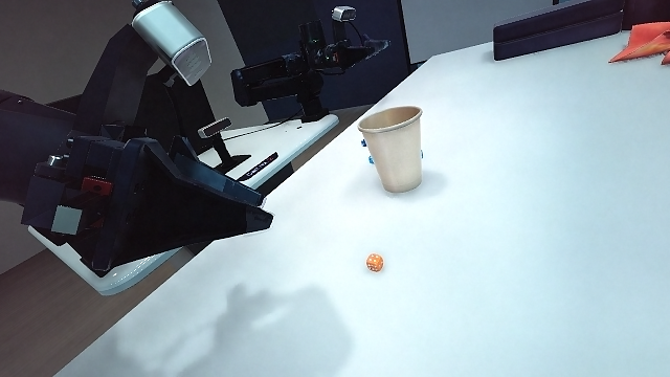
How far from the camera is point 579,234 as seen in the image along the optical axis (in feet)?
0.71

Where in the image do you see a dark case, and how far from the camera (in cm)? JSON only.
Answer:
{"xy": [544, 23], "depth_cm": 68.1}

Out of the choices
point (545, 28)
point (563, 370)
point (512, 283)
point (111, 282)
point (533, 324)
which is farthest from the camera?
point (545, 28)

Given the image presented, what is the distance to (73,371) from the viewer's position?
0.26 meters

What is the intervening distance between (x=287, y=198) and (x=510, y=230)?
0.30 metres

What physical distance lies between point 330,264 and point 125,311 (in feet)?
6.01

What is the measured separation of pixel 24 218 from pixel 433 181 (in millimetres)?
346

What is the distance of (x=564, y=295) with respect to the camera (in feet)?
0.59

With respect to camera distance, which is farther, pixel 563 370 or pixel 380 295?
pixel 380 295

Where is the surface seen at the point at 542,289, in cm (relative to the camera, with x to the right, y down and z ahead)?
(14.8, 7.2, 18.9)

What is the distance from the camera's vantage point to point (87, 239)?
38.9 cm

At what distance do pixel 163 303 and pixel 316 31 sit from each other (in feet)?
2.18

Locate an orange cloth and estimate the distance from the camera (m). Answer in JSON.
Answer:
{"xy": [644, 42], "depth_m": 0.513}

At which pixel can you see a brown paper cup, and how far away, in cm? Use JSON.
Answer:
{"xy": [401, 156], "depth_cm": 31.3}

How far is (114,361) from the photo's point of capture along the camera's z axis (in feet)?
0.83

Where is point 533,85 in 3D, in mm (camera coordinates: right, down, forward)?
(391, -203, 523)

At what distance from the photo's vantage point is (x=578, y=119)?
0.36m

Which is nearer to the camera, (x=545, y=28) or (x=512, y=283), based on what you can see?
(x=512, y=283)

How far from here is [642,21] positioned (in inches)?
23.81

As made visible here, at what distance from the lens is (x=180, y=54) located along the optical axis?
0.440 ft
